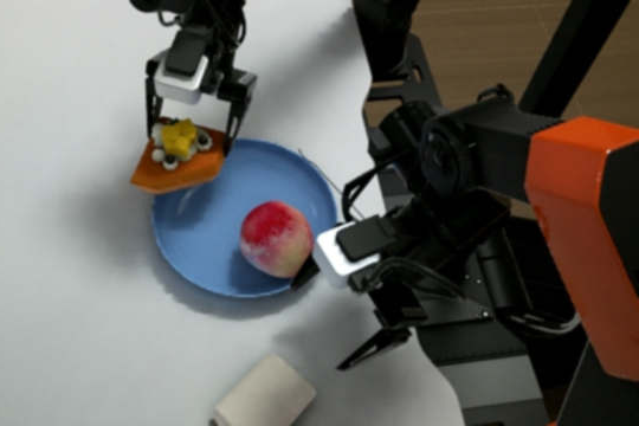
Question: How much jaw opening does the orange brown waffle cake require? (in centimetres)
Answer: Side to side, the width of the orange brown waffle cake is about 7.8 centimeters.

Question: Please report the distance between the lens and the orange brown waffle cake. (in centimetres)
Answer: The depth of the orange brown waffle cake is 77.5 centimeters.

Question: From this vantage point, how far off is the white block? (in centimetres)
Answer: From where the picture was taken, the white block is about 69.5 centimeters away.

